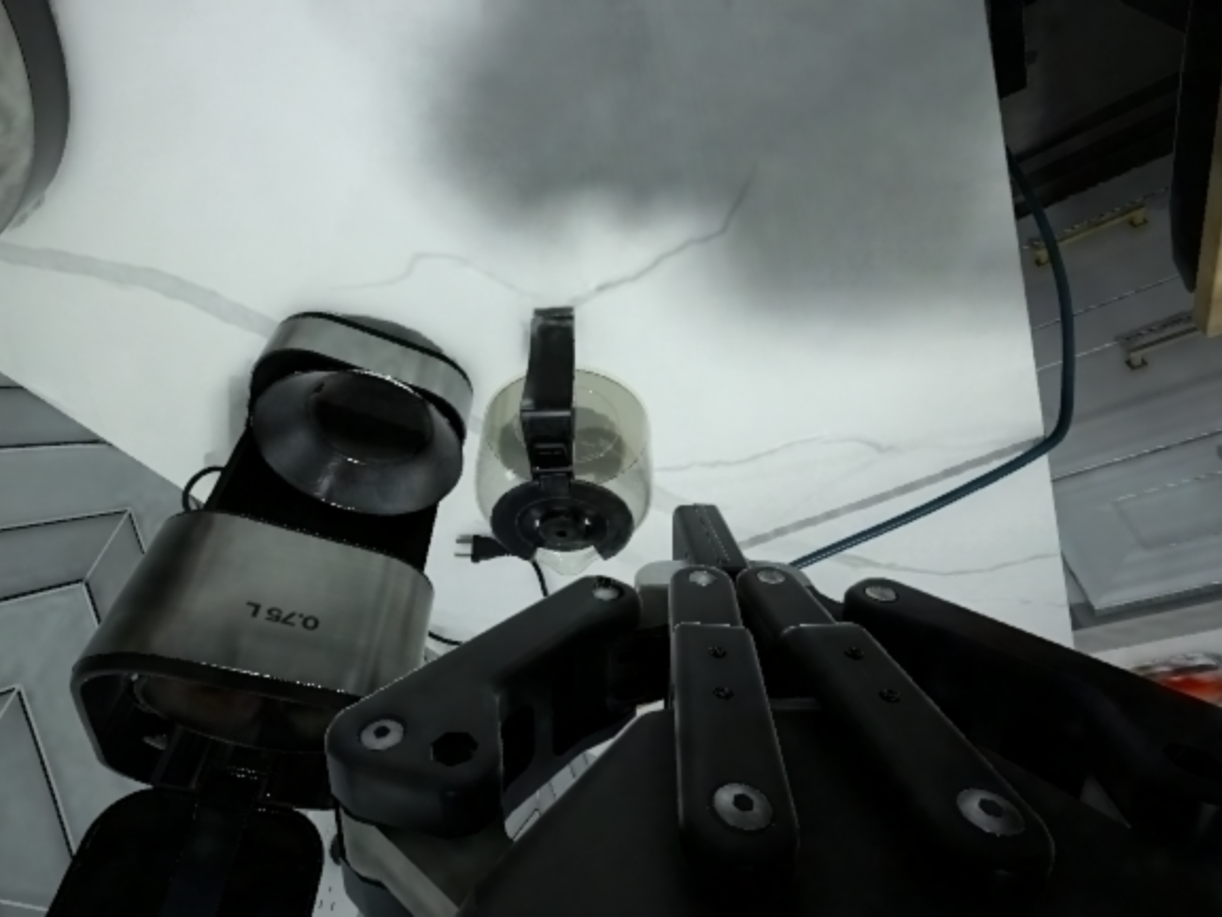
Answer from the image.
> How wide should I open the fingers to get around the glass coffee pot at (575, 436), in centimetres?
approximately 13.1 cm
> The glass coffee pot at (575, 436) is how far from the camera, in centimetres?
approximately 40.2 cm
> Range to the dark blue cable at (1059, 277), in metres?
approximately 0.570 m
